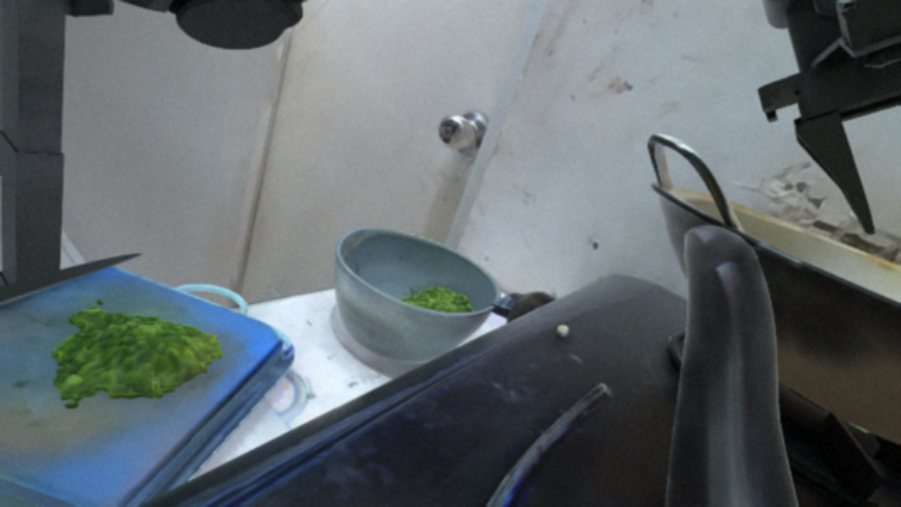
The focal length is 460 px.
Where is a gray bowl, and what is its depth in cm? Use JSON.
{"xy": [380, 320], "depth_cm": 38.2}
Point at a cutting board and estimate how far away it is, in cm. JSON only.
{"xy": [96, 445], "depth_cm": 22.5}
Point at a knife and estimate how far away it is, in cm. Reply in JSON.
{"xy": [42, 282], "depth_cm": 31.4}
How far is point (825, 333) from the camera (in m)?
0.201
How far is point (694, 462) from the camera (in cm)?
10.3
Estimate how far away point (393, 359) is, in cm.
41.0
